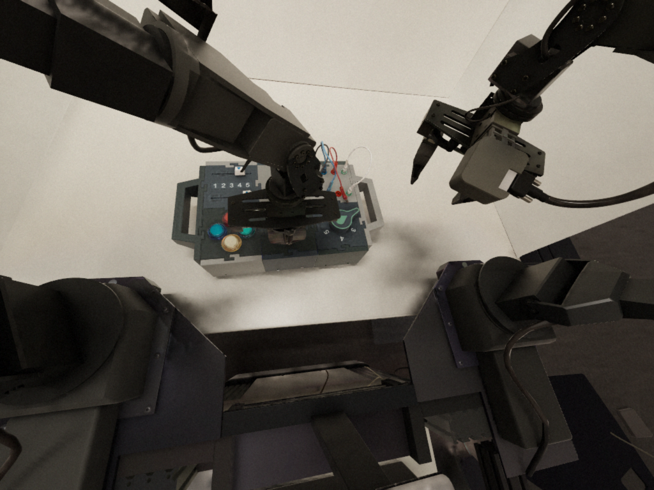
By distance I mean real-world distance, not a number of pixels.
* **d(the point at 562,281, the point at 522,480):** 28.4 cm
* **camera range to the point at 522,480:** 31.7 cm
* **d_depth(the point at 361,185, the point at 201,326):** 9.3 cm
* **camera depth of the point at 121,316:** 25.4 cm
